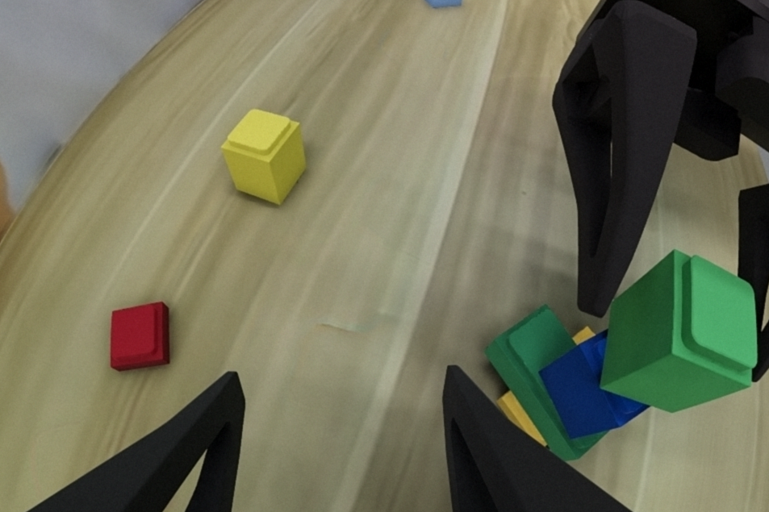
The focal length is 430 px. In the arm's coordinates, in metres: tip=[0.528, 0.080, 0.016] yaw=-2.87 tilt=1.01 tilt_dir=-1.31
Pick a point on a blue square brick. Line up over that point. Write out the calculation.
Blue square brick: at (574, 412)
Where the gripper would land: (348, 419)
Error right in the image ≈ 0.086 m
Error up in the image ≈ -0.007 m
Image right, in the arm's axes = (cos(yaw), sin(yaw)) = (cos(-2.87), sin(-2.87)) = (-0.963, -0.268)
Image up, in the arm's axes = (-sin(yaw), cos(yaw)) = (0.268, -0.963)
Move = error right × image right + error up × image up = 0.086 × (-0.963, -0.268) + (-0.007) × (0.268, -0.963) = (-0.085, -0.016) m
Target = tip + move = (0.528, 0.080) + (-0.085, -0.016) = (0.443, 0.064) m
Distance to move = √((-0.085)² + (-0.016)²) = 0.086 m
Lined up already (within 0.02 m)? 0.086 ≥ 0.02, so no
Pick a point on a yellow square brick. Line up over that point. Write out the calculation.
Yellow square brick: at (268, 140)
Where the gripper would land: (348, 419)
Error right in the image ≈ -0.044 m
Error up in the image ≈ 0.130 m
Image right, in the arm's axes = (cos(yaw), sin(yaw)) = (cos(-2.87), sin(-2.87)) = (-0.963, -0.268)
Image up, in the arm's axes = (-sin(yaw), cos(yaw)) = (0.268, -0.963)
Move = error right × image right + error up × image up = -0.044 × (-0.963, -0.268) + 0.130 × (0.268, -0.963) = (0.077, -0.113) m
Target = tip + move = (0.528, 0.080) + (0.077, -0.113) = (0.605, -0.033) m
Distance to move = √(0.077² + (-0.113)²) = 0.137 m
Lined up already (within 0.02 m)? 0.137 ≥ 0.02, so no
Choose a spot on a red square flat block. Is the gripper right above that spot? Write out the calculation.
Red square flat block: at (130, 349)
Where the gripper would land: (348, 419)
Error right in the image ≈ -0.110 m
Error up in the image ≈ 0.026 m
Image right, in the arm's axes = (cos(yaw), sin(yaw)) = (cos(-2.87), sin(-2.87)) = (-0.963, -0.268)
Image up, in the arm's axes = (-sin(yaw), cos(yaw)) = (0.268, -0.963)
Move = error right × image right + error up × image up = -0.110 × (-0.963, -0.268) + 0.026 × (0.268, -0.963) = (0.113, 0.004) m
Target = tip + move = (0.528, 0.080) + (0.113, 0.004) = (0.641, 0.084) m
Distance to move = √(0.113² + 0.004²) = 0.113 m
Lined up (within 0.02 m)? 0.113 ≥ 0.02, so no
